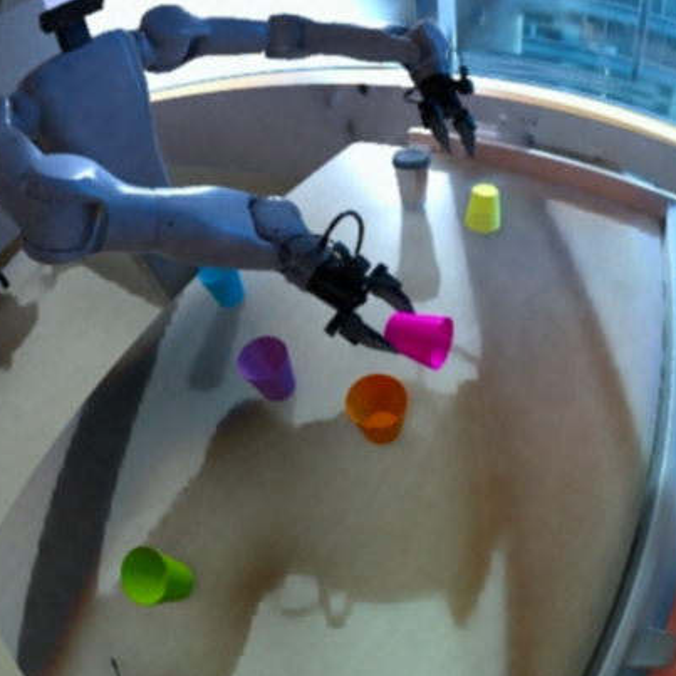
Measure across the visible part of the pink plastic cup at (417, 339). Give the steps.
Physical size ≈ 6.2 cm
Edge pixels: (415, 360), (420, 315)
Apparent size = √((420 − 415)² + (360 − 315)²) = 45 px
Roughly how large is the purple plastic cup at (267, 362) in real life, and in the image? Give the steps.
Physical size ≈ 9.5 cm
Edge pixels: (248, 343), (293, 388)
Apparent size = √((293 − 248)² + (388 − 343)²) = 64 px
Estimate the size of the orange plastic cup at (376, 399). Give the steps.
Physical size ≈ 9.3 cm
Edge pixels: (376, 374), (376, 444)
Apparent size = 444 − 374 = 70 px
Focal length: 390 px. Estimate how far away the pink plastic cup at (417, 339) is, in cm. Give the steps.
Depth = focal length × physical size ÷ apparent size = 390 × 6.2 ÷ 45 = 53.7 cm
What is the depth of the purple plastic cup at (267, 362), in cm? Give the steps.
Depth = focal length × physical size ÷ apparent size = 390 × 9.5 ÷ 64 = 57.9 cm
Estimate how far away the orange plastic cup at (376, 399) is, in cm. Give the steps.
Depth = focal length × physical size ÷ apparent size = 390 × 9.3 ÷ 70 = 51.8 cm
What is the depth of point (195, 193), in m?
0.43
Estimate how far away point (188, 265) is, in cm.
79.6
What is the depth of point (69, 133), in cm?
42.4
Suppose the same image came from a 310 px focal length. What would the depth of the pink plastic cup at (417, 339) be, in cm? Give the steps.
Depth = focal length × physical size ÷ apparent size = 310 × 6.2 ÷ 45 = 42.7 cm
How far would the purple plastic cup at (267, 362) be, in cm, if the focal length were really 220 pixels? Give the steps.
Depth = focal length × physical size ÷ apparent size = 220 × 9.5 ÷ 64 = 32.7 cm
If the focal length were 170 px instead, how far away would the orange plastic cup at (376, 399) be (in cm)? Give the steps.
Depth = focal length × physical size ÷ apparent size = 170 × 9.3 ÷ 70 = 22.6 cm
